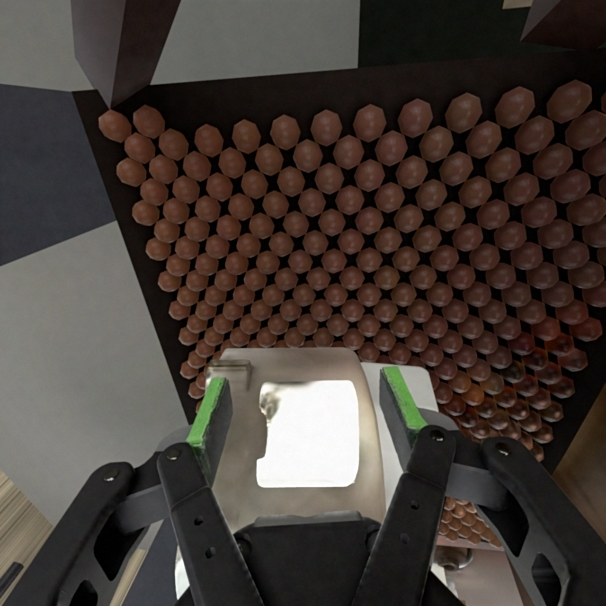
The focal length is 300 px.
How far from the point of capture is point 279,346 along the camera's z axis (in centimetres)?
27.3

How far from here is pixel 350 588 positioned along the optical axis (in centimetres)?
6.9

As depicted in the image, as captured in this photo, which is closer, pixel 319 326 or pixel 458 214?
pixel 458 214

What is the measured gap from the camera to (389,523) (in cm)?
7.5

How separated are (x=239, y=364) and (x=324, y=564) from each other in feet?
0.394

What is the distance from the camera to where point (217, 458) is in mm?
124

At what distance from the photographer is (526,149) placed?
17.0cm

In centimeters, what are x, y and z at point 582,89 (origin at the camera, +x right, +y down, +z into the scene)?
(14.0, -10.7, 15.2)

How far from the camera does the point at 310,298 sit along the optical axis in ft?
0.785

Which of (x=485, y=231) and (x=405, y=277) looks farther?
(x=405, y=277)

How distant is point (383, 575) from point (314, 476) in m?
0.057

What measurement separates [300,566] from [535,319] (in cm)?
22.4

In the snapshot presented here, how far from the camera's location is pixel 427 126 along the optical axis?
17.4cm

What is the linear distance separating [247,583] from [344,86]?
223 mm

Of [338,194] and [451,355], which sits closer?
[338,194]

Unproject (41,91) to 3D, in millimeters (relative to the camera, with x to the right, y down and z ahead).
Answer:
(-257, -208, 298)

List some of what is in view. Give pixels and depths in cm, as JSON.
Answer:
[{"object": "brown bead mat", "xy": [434, 195], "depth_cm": 18.5}]

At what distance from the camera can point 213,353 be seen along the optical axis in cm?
29.6
